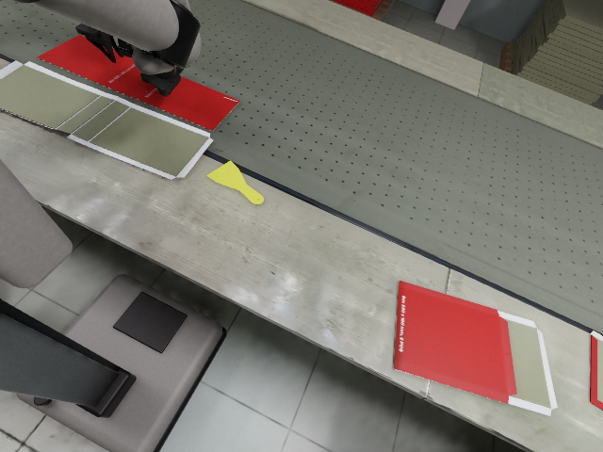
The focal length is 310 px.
Q: How far from the camera would you say the grey cover at pixel (103,127) is?
A: approx. 31.1 inches
Q: what depth is the spot at pixel (382,275) at
A: approx. 27.9 inches
Q: Find the depth of the yellow scraper at pixel (227,169).
A: approx. 31.1 inches
Q: Which one's further back, the spot at pixel (415,298) or the spot at pixel (226,146)?
A: the spot at pixel (226,146)
Q: Which one's further back, the red cover at pixel (470,350) or the spot at pixel (163,45)?
A: the red cover at pixel (470,350)
